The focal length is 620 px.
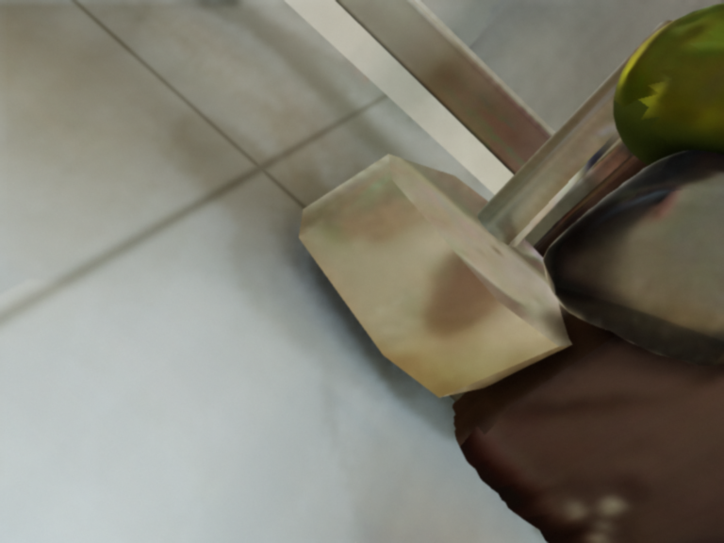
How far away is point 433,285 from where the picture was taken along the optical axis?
299 mm

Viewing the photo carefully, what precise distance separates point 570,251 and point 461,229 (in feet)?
0.251

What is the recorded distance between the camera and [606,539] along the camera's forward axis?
0.320 metres

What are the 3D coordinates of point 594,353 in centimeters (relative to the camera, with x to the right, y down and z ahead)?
(10.7, 3.8, 28.8)

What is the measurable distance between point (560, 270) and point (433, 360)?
0.256 feet

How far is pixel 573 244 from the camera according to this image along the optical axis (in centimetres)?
26.0

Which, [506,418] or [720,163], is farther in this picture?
[506,418]

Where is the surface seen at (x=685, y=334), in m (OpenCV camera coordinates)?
(0.133, 0.026, 0.256)

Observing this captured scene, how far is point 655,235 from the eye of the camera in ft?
0.826

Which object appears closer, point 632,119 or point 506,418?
point 632,119

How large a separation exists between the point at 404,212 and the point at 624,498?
0.581 ft

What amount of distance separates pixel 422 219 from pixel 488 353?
7.2 centimetres

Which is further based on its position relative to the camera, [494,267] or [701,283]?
[494,267]

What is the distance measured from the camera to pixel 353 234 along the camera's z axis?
32.8cm

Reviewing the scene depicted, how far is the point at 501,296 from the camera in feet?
0.945

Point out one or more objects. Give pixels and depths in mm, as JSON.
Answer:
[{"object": "beige angular block", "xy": [397, 251], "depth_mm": 312}]

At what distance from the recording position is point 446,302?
0.966 ft

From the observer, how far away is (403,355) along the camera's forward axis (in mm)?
307
